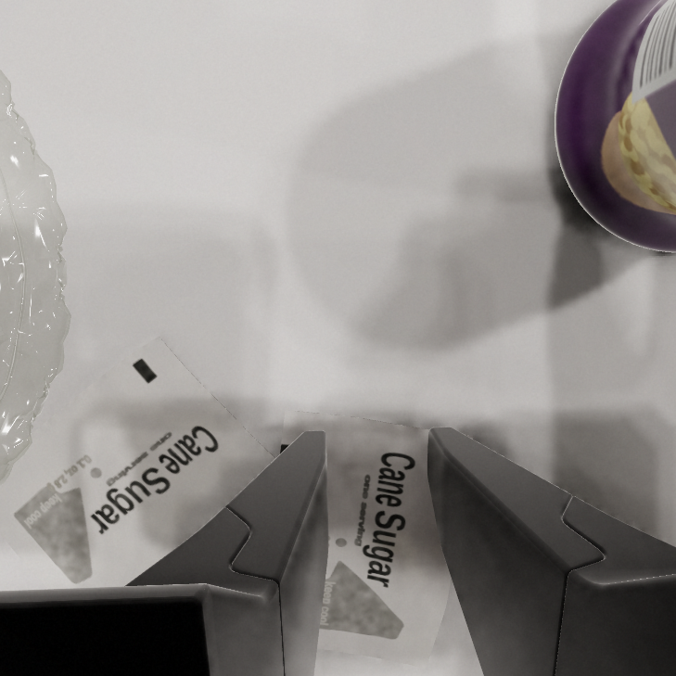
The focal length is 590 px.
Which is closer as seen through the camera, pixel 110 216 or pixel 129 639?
pixel 129 639

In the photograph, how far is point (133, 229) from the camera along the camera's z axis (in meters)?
0.114

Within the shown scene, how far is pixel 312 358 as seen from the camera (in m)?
0.118

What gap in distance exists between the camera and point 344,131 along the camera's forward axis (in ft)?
0.364

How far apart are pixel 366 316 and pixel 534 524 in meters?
0.057

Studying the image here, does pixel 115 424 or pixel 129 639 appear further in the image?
pixel 115 424

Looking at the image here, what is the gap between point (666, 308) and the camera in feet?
0.383

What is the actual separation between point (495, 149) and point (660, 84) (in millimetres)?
38

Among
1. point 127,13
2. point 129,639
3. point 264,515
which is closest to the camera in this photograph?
point 129,639

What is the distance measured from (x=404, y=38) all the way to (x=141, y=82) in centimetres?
5.0

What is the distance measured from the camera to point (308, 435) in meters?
0.104

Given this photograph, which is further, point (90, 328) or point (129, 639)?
point (90, 328)

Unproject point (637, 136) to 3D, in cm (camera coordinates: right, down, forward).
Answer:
(4.4, -2.9, 8.6)

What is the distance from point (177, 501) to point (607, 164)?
10.3 cm

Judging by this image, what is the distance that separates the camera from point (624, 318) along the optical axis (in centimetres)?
11.7

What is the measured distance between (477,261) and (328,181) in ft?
0.108

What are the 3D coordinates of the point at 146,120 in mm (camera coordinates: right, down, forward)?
(-36, -41, 110)

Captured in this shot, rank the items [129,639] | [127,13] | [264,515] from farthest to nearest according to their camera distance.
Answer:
[127,13] > [264,515] > [129,639]

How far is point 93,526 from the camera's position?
0.121 meters

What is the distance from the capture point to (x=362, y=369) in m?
0.118

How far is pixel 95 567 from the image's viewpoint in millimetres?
122

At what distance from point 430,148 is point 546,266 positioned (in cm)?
3.2

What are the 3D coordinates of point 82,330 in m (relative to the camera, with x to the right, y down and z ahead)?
(-0.051, -0.001, 0.117)
